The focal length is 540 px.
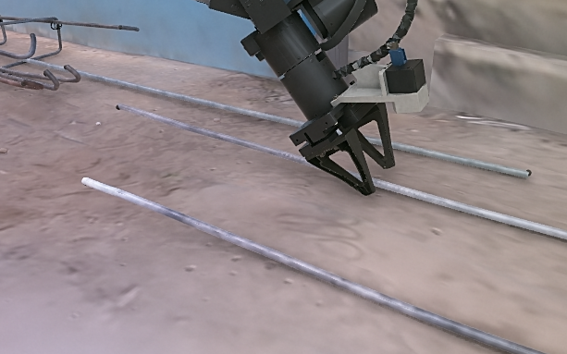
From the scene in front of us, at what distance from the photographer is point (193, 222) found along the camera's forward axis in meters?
0.54

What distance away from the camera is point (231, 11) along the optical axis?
1.658ft

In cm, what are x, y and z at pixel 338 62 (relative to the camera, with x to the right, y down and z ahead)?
(8.9, -18.3, 84.5)

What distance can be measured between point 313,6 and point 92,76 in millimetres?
557

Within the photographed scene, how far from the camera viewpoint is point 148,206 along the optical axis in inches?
22.38

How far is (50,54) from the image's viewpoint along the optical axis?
1.11 meters

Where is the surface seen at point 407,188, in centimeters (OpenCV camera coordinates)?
(13.3, 1.2, 57.0)

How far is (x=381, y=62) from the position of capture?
2.791ft

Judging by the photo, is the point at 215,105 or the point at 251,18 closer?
the point at 251,18

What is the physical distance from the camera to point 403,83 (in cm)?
49.9

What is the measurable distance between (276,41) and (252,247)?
8.09 inches

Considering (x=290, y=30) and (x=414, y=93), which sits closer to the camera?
(x=414, y=93)

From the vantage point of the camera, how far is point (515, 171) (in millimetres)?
606

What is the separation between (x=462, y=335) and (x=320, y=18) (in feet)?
1.06

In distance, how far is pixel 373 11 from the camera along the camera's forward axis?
54.8 centimetres

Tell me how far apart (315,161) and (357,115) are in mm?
68

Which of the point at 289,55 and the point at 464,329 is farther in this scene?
the point at 289,55

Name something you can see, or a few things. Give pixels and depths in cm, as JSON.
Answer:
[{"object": "grey steel rebar cage", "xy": [44, 19], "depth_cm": 107.0}]
